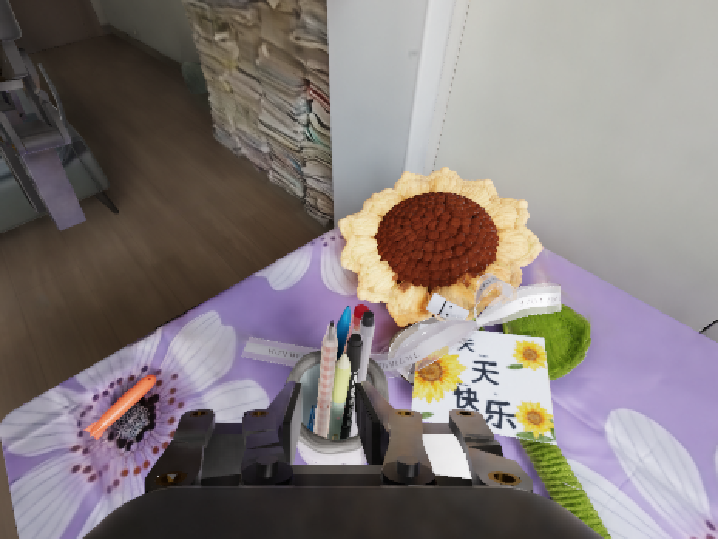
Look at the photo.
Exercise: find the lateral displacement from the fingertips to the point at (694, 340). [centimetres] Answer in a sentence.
To be in line with the point at (694, 340), the fingertips should slide 37.5 cm right.
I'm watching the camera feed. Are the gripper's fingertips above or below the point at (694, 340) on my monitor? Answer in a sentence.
The gripper's fingertips appear below the point at (694, 340) in the 2D image.
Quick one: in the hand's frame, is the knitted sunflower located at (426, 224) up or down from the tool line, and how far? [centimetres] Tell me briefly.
Shift 13.5 cm up.
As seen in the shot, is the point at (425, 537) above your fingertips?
No.
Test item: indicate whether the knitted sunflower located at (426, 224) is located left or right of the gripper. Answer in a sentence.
Relative to the end effector, the knitted sunflower located at (426, 224) falls on the right.
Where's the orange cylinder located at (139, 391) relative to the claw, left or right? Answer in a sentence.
The lateral correction needed for the orange cylinder located at (139, 391) is to the left.
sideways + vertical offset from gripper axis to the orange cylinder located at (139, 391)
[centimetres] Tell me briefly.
Shift 18.0 cm left and 3.2 cm down.
